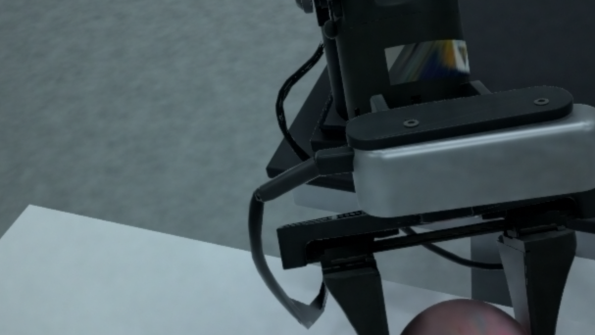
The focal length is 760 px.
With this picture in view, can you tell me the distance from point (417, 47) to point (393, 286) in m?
0.284

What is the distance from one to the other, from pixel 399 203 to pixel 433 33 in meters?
0.091

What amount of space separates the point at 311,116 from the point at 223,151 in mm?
1267

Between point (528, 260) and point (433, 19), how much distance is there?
109 millimetres

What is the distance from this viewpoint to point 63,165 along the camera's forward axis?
1.919 m

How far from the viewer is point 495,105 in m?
0.267

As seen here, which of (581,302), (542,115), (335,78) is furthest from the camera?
(581,302)

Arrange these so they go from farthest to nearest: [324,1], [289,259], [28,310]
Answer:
[28,310] → [324,1] → [289,259]

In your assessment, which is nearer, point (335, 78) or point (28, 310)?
point (335, 78)

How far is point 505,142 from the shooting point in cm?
25.5

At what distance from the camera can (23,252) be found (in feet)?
2.150

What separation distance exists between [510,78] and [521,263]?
0.303 meters

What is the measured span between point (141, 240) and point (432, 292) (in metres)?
0.248

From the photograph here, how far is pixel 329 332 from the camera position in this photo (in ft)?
1.787

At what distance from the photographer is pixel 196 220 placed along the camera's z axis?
1699 mm

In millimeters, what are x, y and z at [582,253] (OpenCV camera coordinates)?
(196, 59, 520)

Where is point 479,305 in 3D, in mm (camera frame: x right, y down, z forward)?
(81, 61, 339)

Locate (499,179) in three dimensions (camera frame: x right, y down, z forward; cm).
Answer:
(6.9, 0.4, 26.0)

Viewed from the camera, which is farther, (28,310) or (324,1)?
(28,310)

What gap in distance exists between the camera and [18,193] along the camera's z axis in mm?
1868

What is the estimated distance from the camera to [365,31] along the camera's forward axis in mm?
324

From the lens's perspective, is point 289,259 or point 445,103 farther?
point 289,259

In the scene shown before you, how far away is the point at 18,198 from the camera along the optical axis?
1855 mm
